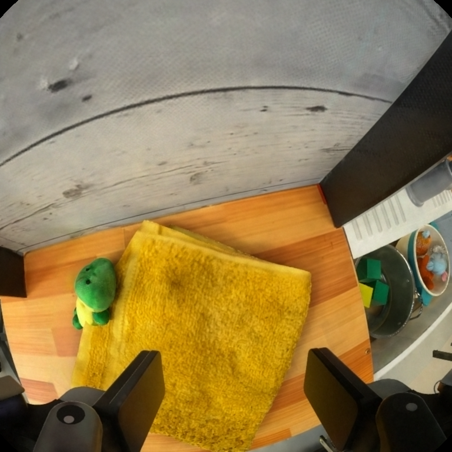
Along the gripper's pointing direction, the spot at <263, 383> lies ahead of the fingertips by 6 cm.
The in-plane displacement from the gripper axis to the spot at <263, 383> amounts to 3 cm right and 5 cm down.
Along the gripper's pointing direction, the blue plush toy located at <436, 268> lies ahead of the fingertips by 16 cm.
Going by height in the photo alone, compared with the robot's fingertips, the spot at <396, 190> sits higher.
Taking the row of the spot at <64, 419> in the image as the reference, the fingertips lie above it.
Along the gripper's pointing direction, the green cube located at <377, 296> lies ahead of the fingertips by 17 cm.
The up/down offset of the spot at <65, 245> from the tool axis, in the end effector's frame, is 5 cm up.
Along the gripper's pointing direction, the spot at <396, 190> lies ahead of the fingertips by 3 cm.
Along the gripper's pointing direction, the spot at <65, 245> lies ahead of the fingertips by 9 cm.
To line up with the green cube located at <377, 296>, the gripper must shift right.
